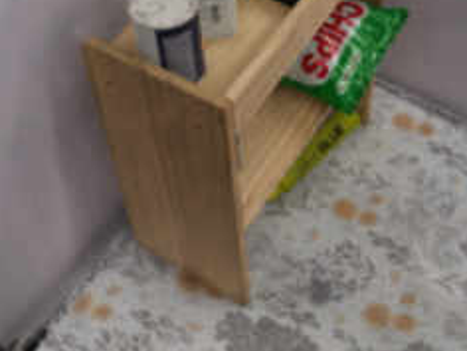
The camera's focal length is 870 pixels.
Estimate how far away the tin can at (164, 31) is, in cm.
93.5
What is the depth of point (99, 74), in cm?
100.8
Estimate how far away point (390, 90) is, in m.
1.550
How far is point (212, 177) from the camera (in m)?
1.033
